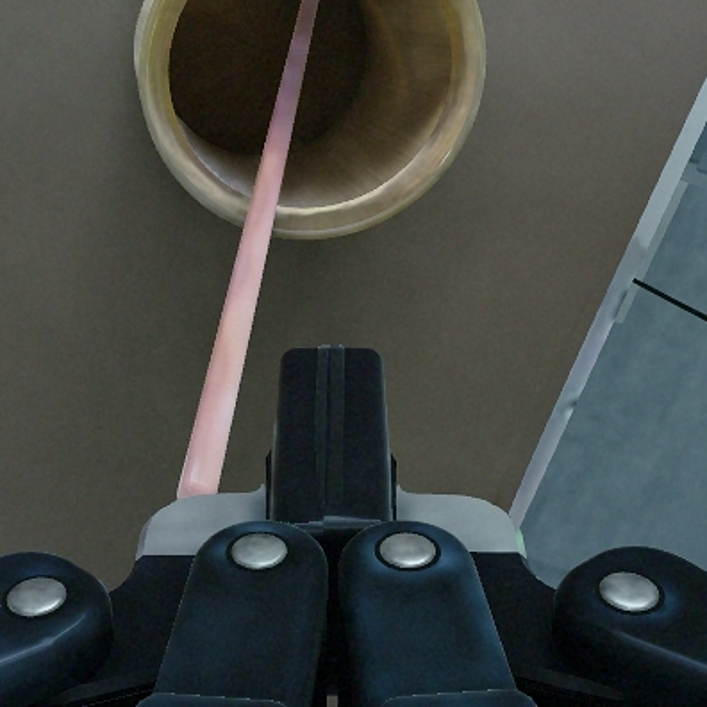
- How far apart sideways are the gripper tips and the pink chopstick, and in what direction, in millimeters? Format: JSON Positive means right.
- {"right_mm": -22}
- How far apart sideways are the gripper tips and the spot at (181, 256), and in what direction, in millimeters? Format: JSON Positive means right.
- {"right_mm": -50}
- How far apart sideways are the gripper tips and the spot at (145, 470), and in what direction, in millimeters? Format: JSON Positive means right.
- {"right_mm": -65}
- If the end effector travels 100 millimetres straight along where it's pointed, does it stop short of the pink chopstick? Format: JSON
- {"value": false}
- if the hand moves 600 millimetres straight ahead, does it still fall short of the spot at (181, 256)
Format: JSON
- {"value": false}
